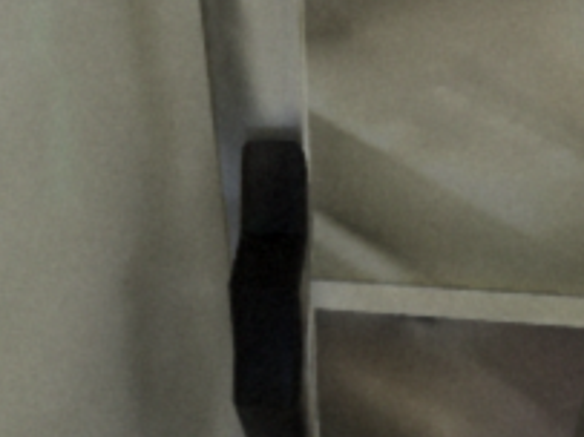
I need to know: is the point at <289, 352> over 7 inches from the camera? Format: JSON
Answer:
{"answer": true}
Distance, the point at <289, 352> to the point at <300, 366> in inches? Format: JSON
Answer:
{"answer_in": 0.3}
How far does the camera sit from the point at <237, 383> in inches? Format: JSON
Answer:
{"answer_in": 12.9}
Camera distance of the point at <234, 291> in inches? Format: JSON
Answer:
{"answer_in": 12.4}
For this image, determine the depth of the point at <297, 150>. In inches, please. Format: JSON
Answer:
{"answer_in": 13.0}
I'm wondering how far the point at <237, 383> is from the point at <234, 291>. In inches, please. Format: JSON
Answer:
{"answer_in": 1.5}
Taking 9 inches as the threshold, is the point at <274, 323> beyond it from the camera? Format: JSON
Answer:
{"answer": true}
